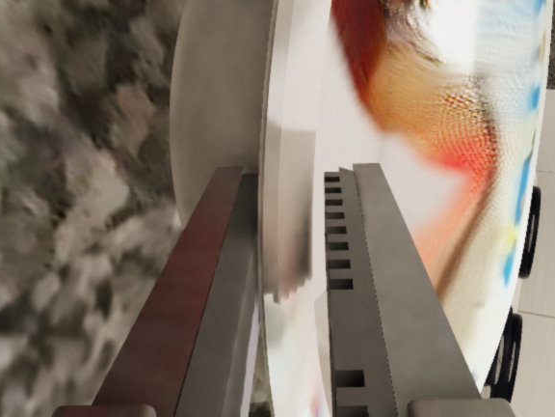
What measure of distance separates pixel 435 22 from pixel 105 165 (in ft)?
0.320

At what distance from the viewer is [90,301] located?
18.2 cm

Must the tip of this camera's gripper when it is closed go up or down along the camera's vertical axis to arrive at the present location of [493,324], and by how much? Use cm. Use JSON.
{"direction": "down", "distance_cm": 3.3}

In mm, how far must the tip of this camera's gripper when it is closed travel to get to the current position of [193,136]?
22

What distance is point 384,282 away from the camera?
0.200 ft

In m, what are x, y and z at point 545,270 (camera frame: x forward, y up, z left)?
(1.665, -0.150, -0.645)

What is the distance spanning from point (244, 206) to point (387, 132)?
12.8 cm

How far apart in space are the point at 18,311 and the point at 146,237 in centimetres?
4.9

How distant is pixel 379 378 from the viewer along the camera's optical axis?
0.048 metres

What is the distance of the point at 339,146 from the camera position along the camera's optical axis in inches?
7.22

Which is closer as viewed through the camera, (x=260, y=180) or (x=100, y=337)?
(x=260, y=180)

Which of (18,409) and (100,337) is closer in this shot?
(18,409)

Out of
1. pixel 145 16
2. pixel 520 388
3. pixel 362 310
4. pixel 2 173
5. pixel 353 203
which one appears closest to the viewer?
pixel 362 310

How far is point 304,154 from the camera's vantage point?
0.079 meters

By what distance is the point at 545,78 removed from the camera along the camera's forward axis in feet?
0.687

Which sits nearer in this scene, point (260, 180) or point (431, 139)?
point (260, 180)

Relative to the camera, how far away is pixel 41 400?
17.1 cm

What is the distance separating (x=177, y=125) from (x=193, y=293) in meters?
0.058

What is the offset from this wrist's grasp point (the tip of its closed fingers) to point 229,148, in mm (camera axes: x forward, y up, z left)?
(2, 9, 9)

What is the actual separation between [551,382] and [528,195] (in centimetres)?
155.8

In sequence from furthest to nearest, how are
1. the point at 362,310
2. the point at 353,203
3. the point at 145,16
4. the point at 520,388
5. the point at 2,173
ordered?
1. the point at 520,388
2. the point at 145,16
3. the point at 2,173
4. the point at 353,203
5. the point at 362,310

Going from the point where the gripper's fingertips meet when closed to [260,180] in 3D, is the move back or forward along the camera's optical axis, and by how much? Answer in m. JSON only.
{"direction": "back", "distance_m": 0.023}

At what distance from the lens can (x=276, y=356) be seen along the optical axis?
0.253 ft

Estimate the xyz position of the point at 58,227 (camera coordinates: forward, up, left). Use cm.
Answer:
(16.8, -0.4, 5.2)

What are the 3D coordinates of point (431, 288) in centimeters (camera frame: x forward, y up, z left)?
(6.0, -0.7, -1.3)

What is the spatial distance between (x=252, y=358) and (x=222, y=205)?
0.019 metres

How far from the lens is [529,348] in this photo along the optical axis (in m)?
1.642
